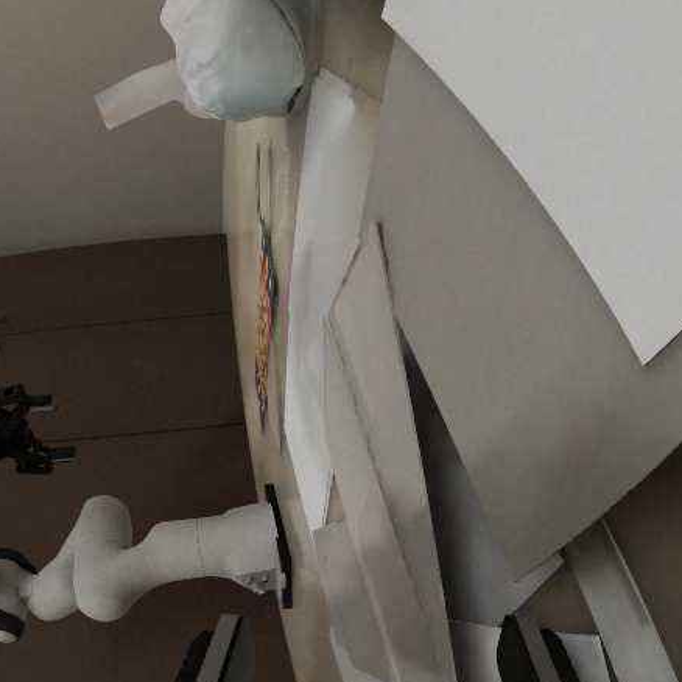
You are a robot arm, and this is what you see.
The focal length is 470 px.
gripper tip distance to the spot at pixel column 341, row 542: 21.8 centimeters.
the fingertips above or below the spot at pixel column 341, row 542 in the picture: Below.
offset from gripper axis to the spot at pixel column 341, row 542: Left by 2.2 centimeters / down by 10.3 centimeters.
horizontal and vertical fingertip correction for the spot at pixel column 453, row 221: Right by 1.7 centimeters / up by 11.0 centimeters.
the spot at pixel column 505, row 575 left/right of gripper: Right.
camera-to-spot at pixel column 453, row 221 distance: 10.0 centimeters.
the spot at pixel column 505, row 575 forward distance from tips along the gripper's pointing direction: 2.7 centimeters.
